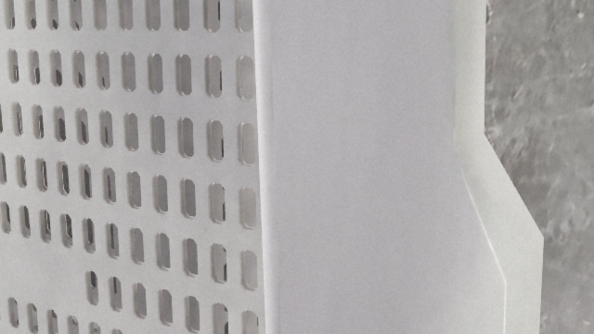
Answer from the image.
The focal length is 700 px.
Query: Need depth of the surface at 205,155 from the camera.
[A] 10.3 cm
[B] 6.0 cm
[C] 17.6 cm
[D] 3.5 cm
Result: C
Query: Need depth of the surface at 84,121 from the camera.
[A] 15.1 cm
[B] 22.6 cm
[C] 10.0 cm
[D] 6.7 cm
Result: B
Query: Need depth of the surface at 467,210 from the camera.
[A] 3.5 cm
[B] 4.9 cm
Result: A
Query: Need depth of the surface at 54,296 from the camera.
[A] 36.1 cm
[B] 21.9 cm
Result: B
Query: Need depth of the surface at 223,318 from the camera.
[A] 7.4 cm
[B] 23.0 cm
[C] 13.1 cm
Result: B
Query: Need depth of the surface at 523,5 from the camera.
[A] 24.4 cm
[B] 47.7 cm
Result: A
